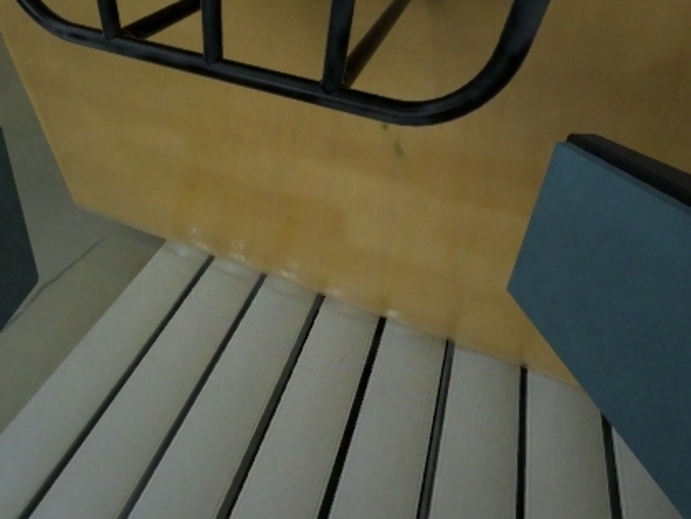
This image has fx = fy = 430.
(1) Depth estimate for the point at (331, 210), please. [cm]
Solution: about 44.3 cm
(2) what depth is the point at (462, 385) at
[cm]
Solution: about 50.9 cm
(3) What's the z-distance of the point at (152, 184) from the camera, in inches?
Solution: about 19.8 in
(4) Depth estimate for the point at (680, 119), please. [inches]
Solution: about 11.6 in
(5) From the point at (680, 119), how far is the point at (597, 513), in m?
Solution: about 0.343 m
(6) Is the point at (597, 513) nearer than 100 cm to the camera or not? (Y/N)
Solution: Y
